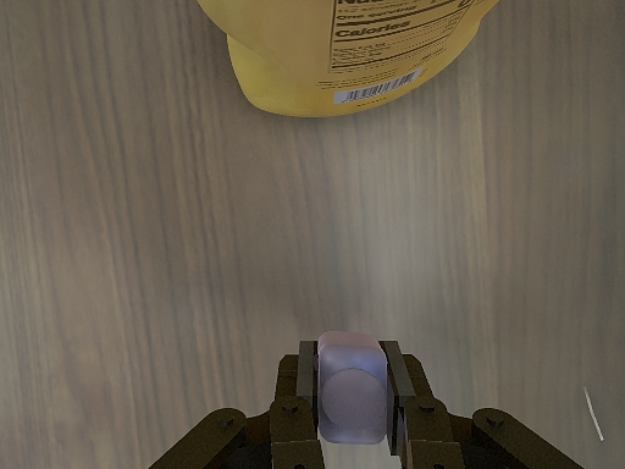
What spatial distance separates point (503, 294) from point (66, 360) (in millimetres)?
199

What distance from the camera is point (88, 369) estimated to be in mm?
239

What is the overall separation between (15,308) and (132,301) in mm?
53

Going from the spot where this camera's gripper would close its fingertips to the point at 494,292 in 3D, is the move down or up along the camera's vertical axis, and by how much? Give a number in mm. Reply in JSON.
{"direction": "up", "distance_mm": 24}

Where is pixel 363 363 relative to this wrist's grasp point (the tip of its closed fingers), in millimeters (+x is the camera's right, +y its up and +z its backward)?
(3, 9, 23)

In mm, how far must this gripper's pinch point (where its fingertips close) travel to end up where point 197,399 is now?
85

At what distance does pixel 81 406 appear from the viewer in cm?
24.0

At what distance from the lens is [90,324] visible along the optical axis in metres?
0.238

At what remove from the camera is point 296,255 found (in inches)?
9.30

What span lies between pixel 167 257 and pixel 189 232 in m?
0.015

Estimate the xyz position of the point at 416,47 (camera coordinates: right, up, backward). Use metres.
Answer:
(0.029, 0.052, -0.148)

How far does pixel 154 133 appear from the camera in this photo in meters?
0.234

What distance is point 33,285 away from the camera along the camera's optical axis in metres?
0.237

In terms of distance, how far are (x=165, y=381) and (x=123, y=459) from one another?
4.1 centimetres

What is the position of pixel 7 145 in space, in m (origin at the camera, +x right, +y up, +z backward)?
(-0.135, 0.039, -0.234)

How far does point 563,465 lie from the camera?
0.130 metres

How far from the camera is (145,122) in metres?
0.233

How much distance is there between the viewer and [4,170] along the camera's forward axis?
0.234 m

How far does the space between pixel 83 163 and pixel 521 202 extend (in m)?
0.196

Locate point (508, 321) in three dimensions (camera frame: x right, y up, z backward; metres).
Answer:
(0.088, -0.039, -0.238)

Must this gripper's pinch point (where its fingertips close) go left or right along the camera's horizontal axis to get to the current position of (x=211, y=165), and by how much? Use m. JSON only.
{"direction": "left", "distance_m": 0.058}

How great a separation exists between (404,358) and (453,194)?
8.3 centimetres
